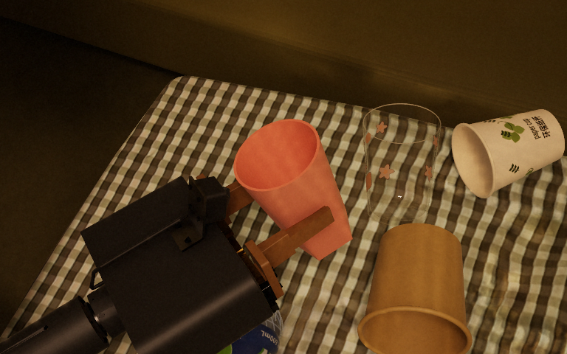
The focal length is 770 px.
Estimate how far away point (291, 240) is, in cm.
53.4
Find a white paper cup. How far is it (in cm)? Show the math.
Location: (483, 159)
Edge pixels: (457, 169), (554, 117)
Span in the image = sqrt((554 - 457)^2 + (169 - 117)^2) = 110 px
True span: about 10.1 cm
Distance from the camera = focal length * true span / span in the image = 770 * 10.1 / 110 = 70.7 cm
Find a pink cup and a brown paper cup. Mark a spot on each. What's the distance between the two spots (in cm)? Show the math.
Pink cup: at (291, 156), depth: about 57.7 cm
Brown paper cup: at (413, 321), depth: about 66.7 cm
Difference across the image: about 17.7 cm
Depth difference = 66.7 - 57.7 = 9.0 cm
Total distance = sqrt(difference across the image^2 + depth difference^2) = sqrt(17.7^2 + 9.0^2) = 19.9 cm
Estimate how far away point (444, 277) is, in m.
0.610
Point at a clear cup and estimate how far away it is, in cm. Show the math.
Location: (400, 150)
Edge pixels: (365, 166), (435, 162)
Span in the image = sqrt((435 - 365)^2 + (166 - 162)^2) = 70 px
True span: about 6.5 cm
Distance from the camera = focal length * true span / span in the image = 770 * 6.5 / 70 = 71.5 cm
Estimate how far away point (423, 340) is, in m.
0.656
